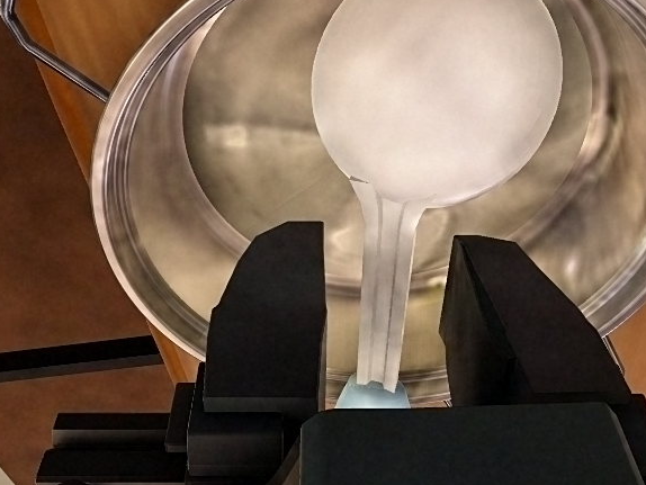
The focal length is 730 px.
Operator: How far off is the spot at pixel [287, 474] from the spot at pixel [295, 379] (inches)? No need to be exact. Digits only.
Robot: 1
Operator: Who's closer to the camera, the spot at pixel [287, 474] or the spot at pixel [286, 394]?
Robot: spot at pixel [287, 474]
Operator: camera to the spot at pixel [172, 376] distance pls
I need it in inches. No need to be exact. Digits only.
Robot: 8
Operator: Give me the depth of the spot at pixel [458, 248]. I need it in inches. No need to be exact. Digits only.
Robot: 5
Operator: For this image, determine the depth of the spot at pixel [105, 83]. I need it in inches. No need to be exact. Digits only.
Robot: 5
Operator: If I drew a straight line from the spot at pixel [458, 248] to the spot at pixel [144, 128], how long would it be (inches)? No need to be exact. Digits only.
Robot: 2
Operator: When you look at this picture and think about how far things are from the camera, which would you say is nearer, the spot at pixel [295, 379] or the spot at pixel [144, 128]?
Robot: spot at pixel [295, 379]
